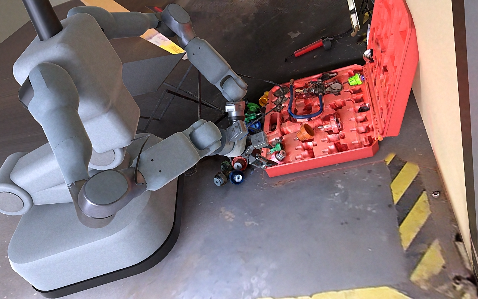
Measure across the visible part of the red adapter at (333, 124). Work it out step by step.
Real span: about 6.9 cm
Endpoints: (324, 121), (341, 127)
Span in the image = sqrt((341 - 324)^2 + (127 - 121)^2) = 18 px
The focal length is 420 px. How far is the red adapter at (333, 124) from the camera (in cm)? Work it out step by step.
Distance = focal length * real span / span in the image = 420 * 6.9 / 18 = 161.0 cm
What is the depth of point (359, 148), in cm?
145.2
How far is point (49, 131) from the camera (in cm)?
97.9
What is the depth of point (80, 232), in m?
1.36
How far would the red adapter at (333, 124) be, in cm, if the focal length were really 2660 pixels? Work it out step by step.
Distance = focal length * real span / span in the image = 2660 * 6.9 / 18 = 1019.7 cm
